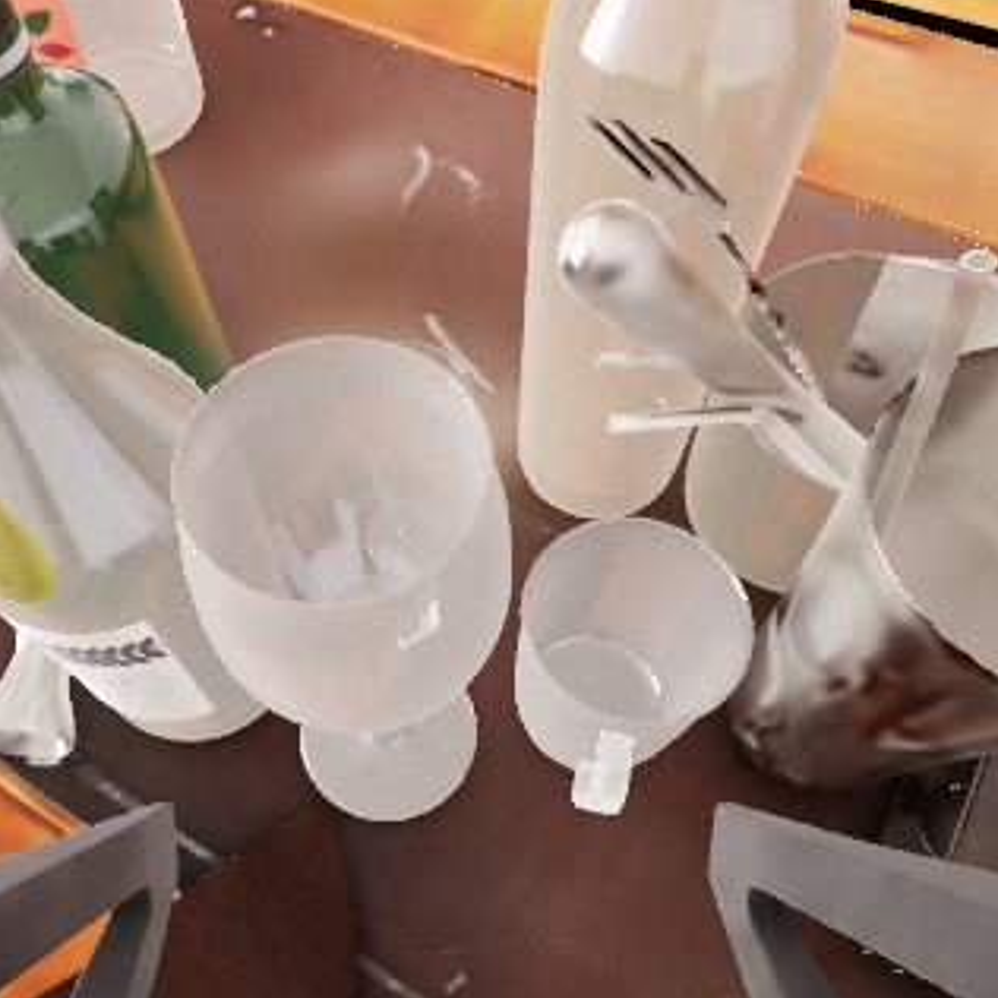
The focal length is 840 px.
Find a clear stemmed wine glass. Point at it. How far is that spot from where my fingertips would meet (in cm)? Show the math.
Where the fingertips would meet: at (444, 840), depth ≈ 14.0 cm
Clear stemmed wine glass: at (288, 472), depth ≈ 22.9 cm
Forward = object depth − fingertip depth = 22.9 − 14.0 = 8.9 cm
Right of the fingertips ≈ -3.7 cm
Down from the fingertips ≈ -7.2 cm
Total distance = √(forward² + right² + down²) = √(8.9² + (-3.7)² + (-7.2)²) = 12.0 cm
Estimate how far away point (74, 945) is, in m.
0.313
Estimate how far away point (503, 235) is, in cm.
45.5
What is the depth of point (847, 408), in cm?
36.4
